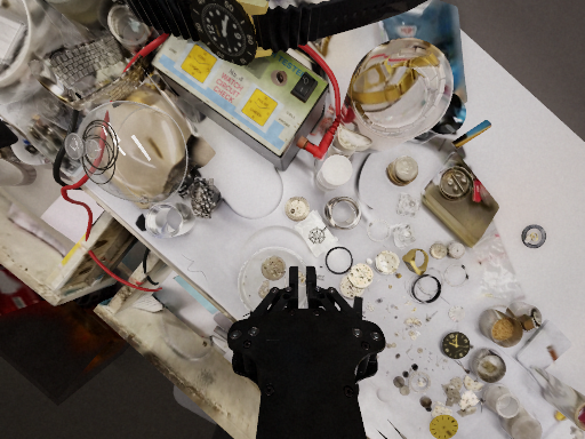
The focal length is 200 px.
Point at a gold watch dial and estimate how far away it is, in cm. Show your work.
Pixel: (441, 422)
Edges: (429, 426), (458, 426)
Size in pixels = 458 - 429 = 29 px
Actual size ≈ 3.1 cm
Depth = focal length × actual size / size in pixels = 200 × 3.1 / 29 = 21.4 cm
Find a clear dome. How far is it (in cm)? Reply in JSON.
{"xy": [115, 140], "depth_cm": 14.6}
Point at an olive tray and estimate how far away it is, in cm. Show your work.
Pixel: (473, 205)
Edges: (436, 173), (488, 226)
Size in pixels = √((488 - 436)² + (226 - 173)²) = 74 px
Actual size ≈ 7.8 cm
Depth = focal length × actual size / size in pixels = 200 × 7.8 / 74 = 21.1 cm
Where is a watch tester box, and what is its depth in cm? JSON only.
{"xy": [275, 108], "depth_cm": 16.7}
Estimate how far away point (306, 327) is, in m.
0.12
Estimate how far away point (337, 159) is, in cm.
17.1
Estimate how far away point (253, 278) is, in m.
0.22
